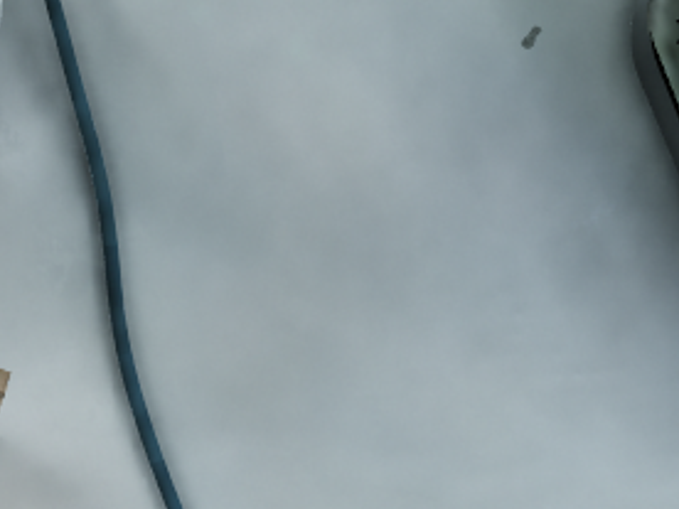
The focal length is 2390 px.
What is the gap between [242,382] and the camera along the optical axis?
1.32 meters

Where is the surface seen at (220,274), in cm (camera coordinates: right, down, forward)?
(-6.6, 1.1, 132.0)

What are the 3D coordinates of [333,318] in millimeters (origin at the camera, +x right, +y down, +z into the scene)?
(-3, 35, 1329)

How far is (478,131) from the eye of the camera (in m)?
1.35

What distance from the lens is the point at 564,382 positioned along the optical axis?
1.35m

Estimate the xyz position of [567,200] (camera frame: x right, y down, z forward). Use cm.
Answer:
(12.9, -3.1, 136.0)

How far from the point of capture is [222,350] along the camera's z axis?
51.81 inches

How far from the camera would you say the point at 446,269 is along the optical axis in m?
1.34

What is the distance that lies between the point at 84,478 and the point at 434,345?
8.16 inches

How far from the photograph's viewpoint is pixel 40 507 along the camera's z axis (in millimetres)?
1289

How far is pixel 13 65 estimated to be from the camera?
1.31 metres

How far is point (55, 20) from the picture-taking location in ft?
4.22

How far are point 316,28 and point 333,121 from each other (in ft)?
0.18

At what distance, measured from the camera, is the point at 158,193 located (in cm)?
131.9
